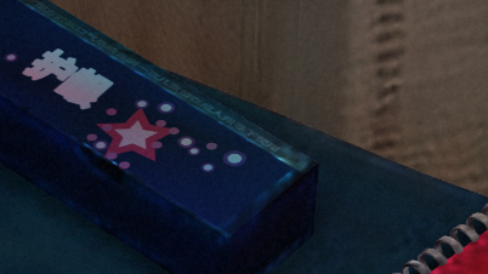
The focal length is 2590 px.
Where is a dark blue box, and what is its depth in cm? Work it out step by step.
Location: (213, 212)
Endpoints: (69, 208), (161, 68)
Size in the image = sqrt((161 - 69)^2 + (208 - 68)^2) = 168 px
Actual size ≈ 6.6 cm
Distance = focal length * actual size / size in the image = 2590 * 6.6 / 168 = 101.8 cm
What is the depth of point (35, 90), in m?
1.005
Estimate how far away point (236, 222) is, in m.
0.947
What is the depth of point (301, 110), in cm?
116.1
